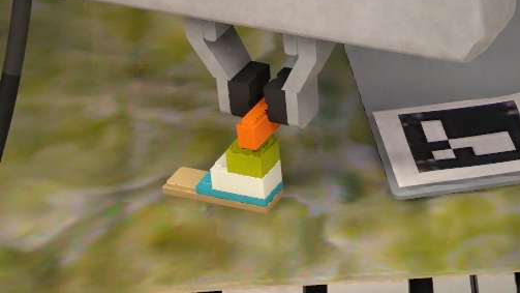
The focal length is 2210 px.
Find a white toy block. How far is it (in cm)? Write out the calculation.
Pixel: (254, 184)
Opposite edges: (209, 170), (281, 181)
Size in the image = √((281 − 209)² + (181 − 170)²) = 73 px
Physical size ≈ 2.9 cm
Distance = focal length × physical size ÷ size in the image = 2210 × 2.9 ÷ 73 = 87.8 cm
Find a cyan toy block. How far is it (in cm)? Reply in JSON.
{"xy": [205, 185], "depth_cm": 89.5}
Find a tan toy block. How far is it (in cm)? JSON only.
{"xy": [189, 180], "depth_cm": 90.3}
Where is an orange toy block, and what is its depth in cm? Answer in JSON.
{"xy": [252, 124], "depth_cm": 85.8}
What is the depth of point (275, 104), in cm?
86.0
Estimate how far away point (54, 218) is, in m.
0.89
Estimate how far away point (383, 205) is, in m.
0.89
